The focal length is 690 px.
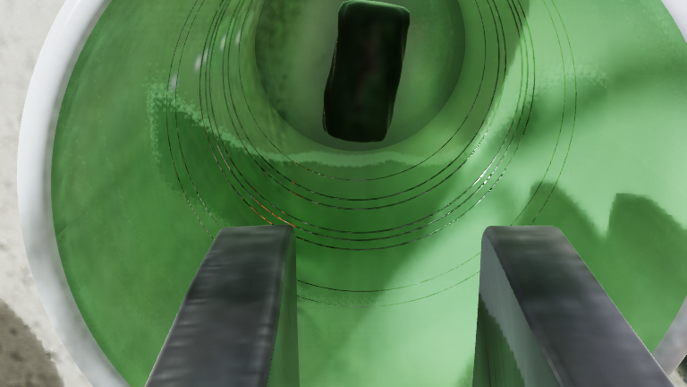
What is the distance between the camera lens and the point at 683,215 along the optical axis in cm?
8.7

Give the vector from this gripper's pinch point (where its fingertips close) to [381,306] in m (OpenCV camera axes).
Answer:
(0.004, 0.011, 0.070)

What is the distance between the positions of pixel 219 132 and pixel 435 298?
2.56 inches

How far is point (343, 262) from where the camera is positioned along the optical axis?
157mm

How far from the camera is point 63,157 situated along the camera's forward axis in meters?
0.082

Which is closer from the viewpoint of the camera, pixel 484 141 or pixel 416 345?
pixel 416 345

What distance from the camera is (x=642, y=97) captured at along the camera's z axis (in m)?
0.095

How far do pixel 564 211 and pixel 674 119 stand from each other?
0.127 feet

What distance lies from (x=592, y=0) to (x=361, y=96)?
0.113 meters

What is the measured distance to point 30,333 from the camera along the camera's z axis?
259 millimetres

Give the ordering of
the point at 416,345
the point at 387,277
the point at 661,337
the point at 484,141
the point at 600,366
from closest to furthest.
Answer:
the point at 600,366
the point at 661,337
the point at 416,345
the point at 387,277
the point at 484,141

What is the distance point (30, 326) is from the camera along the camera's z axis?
258 millimetres

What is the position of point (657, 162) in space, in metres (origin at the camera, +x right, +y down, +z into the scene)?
(0.043, -0.004, 0.094)

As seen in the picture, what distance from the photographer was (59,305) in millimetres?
83

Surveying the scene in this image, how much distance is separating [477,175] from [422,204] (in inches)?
0.66

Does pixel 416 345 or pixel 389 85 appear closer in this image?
pixel 416 345

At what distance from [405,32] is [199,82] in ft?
0.257

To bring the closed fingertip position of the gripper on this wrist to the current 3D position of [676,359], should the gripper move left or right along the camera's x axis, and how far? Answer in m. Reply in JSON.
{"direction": "right", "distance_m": 0.037}

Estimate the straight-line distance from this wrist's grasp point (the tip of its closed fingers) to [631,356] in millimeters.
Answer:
29

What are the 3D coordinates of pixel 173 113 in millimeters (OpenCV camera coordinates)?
(-32, -15, 131)

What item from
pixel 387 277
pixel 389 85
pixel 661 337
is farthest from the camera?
pixel 389 85

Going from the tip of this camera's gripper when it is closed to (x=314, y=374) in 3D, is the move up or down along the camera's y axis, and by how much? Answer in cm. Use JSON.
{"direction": "down", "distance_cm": 1.9}

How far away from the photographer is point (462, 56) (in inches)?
8.40

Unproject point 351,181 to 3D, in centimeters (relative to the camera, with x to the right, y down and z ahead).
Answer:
(0.2, -0.4, 20.1)

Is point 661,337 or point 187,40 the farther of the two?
point 187,40

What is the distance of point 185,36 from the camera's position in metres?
0.125
